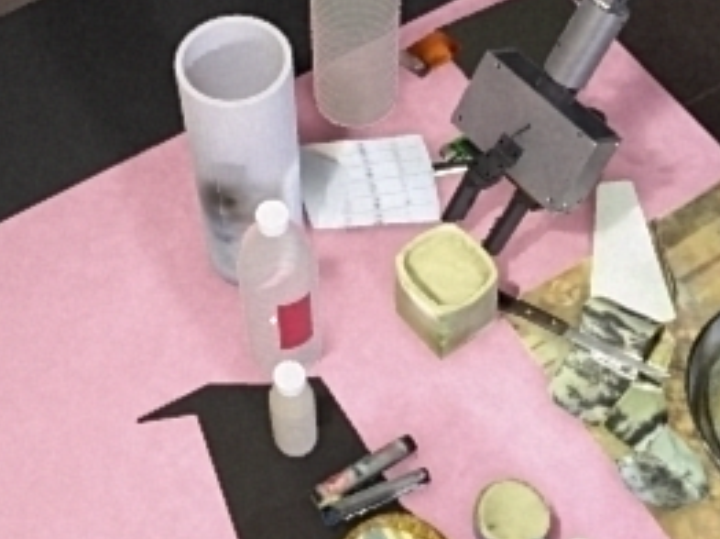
The span of the pale square block at pixel (443, 287) from edge to edge is 0.10 m.
The pale square block at pixel (443, 287) sits 1.33 m from the camera.
